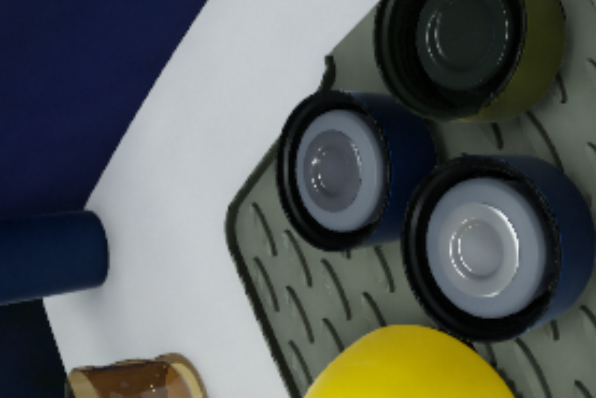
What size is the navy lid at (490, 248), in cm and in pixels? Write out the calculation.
Real size ≈ 7.1 cm
Opposite edges: (400, 252), (595, 244)
Apparent size = √((595 - 400)² + (252 - 244)²) = 195 px
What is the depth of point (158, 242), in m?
0.43
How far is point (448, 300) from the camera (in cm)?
24.3
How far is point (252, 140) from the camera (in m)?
0.35
